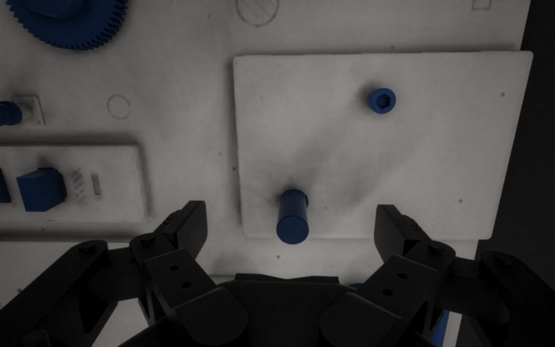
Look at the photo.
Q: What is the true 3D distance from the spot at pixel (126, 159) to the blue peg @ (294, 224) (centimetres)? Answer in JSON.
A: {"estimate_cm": 11.1}
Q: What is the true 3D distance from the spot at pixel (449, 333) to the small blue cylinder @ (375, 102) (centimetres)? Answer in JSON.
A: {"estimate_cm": 18.6}
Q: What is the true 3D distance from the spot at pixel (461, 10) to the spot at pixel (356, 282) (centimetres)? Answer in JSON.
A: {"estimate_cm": 17.5}
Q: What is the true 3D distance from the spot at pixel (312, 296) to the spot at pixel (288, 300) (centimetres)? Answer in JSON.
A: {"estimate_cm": 0.7}
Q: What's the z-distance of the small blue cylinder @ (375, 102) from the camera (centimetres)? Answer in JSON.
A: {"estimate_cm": 14.3}
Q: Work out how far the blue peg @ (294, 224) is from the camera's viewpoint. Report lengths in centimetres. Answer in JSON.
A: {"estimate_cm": 14.1}
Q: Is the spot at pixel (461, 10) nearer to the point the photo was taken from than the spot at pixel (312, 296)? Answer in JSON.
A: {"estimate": false}
